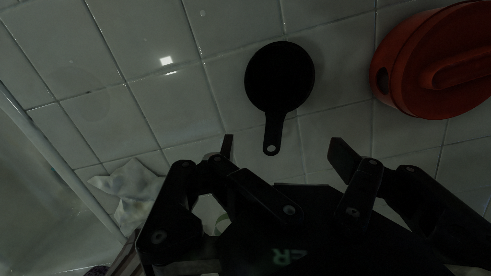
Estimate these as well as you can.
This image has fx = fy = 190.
Input: Give me the fingertip distance to the crumpled white tissue near (141, 183).
[1] 386 millimetres [2] 195 millimetres [3] 542 millimetres [4] 274 millimetres
Output: [4] 274 millimetres
Input: Give me the fingertip distance to the red round container.
[1] 190 millimetres [2] 103 millimetres
Output: [1] 190 millimetres
Input: Give me the fingertip distance to the black cup near (284, 71).
[1] 126 millimetres [2] 266 millimetres
Output: [1] 126 millimetres
Input: Give me the fingertip distance to the used tissue near (133, 209).
[1] 90 millimetres [2] 313 millimetres [3] 168 millimetres [4] 48 millimetres
Output: [2] 313 millimetres
Input: Give me the fingertip distance to point (421, 159).
[1] 598 millimetres [2] 307 millimetres
Output: [2] 307 millimetres
Input: Give me the fingertip distance to point (134, 5).
[1] 234 millimetres [2] 126 millimetres
Output: [1] 234 millimetres
